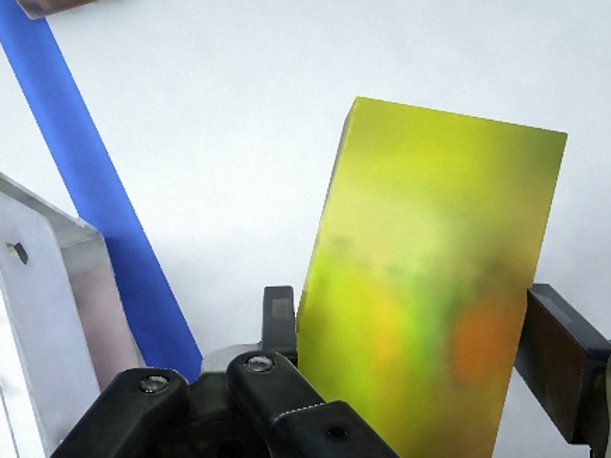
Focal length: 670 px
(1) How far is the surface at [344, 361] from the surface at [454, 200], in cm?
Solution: Approx. 4.7cm.
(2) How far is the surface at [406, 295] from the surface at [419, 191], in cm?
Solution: Approx. 2.5cm.
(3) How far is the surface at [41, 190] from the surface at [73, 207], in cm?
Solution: Approx. 1.7cm.
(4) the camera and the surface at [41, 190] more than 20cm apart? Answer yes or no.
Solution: Yes.
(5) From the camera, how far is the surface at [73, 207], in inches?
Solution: Approx. 11.6in.
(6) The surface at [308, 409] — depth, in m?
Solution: Approx. 0.098m.
